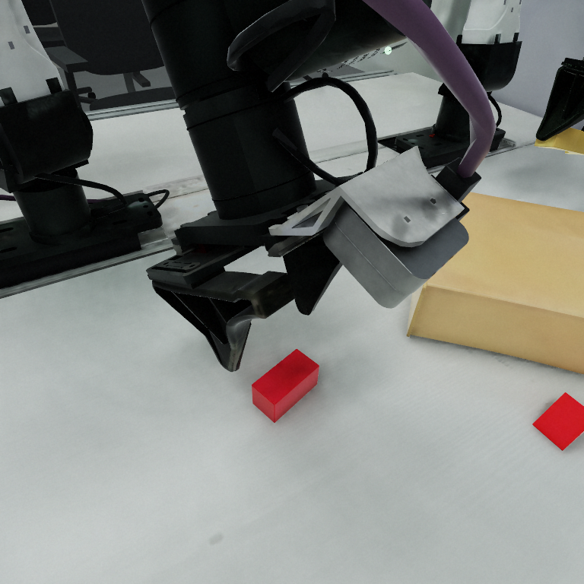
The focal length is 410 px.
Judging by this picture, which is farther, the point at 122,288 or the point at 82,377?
the point at 122,288

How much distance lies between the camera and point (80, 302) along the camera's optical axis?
0.402m

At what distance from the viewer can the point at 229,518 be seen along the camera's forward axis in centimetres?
26.0

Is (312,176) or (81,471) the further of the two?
(81,471)

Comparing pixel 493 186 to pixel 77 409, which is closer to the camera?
pixel 77 409

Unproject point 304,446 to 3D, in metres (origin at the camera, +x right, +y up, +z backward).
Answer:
(0.009, -0.112, -0.297)

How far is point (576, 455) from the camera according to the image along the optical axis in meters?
0.298

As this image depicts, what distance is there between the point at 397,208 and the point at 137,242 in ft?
1.295

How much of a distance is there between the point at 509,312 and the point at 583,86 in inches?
12.04

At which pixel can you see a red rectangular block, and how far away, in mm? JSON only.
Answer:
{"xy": [293, 369], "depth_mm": 317}

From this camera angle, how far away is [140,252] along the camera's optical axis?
1.550 ft

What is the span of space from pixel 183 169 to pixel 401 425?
1.559 ft

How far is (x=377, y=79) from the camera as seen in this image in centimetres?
99.8

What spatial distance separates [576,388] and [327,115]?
64.4 cm

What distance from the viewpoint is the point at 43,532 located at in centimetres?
25.1

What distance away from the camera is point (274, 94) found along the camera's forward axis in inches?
7.76

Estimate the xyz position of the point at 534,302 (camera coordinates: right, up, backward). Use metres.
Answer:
(0.192, -0.008, -0.323)

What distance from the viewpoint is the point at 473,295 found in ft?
1.084
